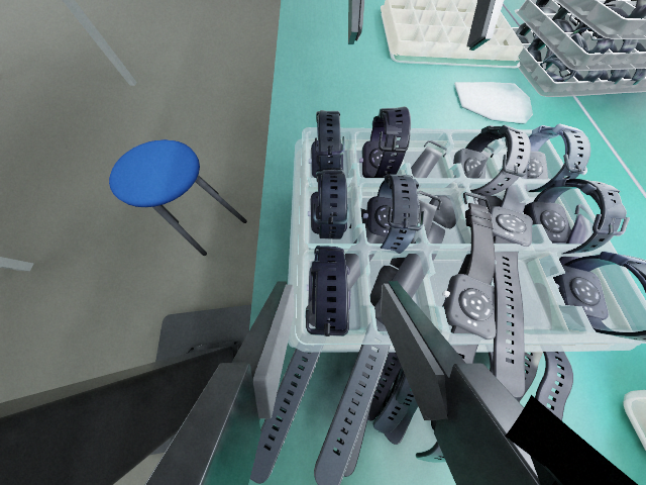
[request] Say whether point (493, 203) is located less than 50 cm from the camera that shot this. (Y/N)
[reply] Y
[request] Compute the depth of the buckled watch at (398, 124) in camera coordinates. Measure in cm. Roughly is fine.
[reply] 17 cm
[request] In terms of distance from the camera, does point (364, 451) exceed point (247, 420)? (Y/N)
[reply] Y
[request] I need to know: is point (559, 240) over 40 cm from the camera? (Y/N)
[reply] N
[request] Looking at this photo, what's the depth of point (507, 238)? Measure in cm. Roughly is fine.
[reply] 18 cm
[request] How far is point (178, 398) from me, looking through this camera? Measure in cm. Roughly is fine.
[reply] 48 cm
